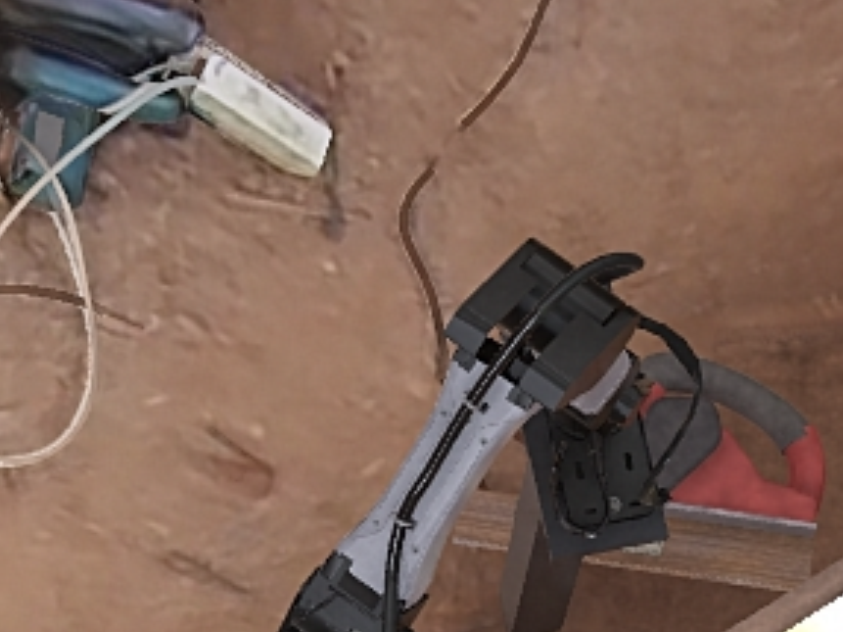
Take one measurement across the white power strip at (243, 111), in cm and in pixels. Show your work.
True size ≈ 15.2 cm
Edges: (197, 80), (323, 164)
Size in pixels = √((323 - 197)² + (164 - 80)²) = 151 px
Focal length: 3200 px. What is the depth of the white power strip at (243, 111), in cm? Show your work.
Distance from the camera = focal length · true size / size in pixels = 3200 · 15.2 / 151 = 322.1 cm
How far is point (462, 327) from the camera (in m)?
2.10
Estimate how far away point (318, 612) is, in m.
2.19
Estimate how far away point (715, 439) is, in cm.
301.4
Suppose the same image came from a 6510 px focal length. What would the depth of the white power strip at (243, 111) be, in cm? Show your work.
Distance from the camera = focal length · true size / size in pixels = 6510 · 15.2 / 151 = 655.3 cm
